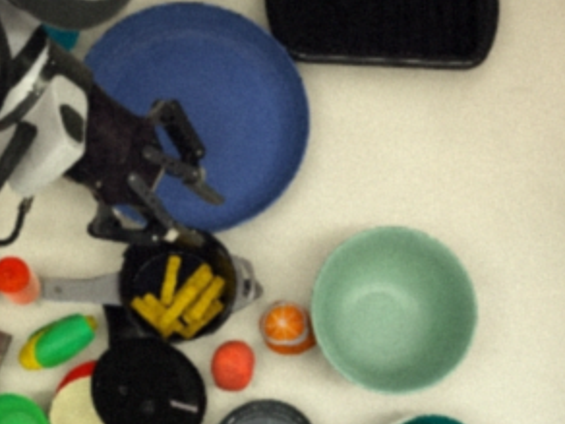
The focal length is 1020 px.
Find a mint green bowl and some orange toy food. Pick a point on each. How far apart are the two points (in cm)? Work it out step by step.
Mint green bowl: pixel (405, 337), depth: about 107.6 cm
Orange toy food: pixel (285, 318), depth: about 103.4 cm
Gap across the image: about 12.9 cm
Depth gap = 107.6 - 103.4 = 4.2 cm
Total distance = sqrt(gap across the image^2 + depth gap^2) = sqrt(12.9^2 + 4.2^2) = 13.6 cm
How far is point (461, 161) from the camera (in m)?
1.122
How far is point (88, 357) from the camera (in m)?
1.047
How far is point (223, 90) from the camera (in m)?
1.091
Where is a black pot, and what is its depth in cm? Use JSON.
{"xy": [130, 281], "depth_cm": 105.4}
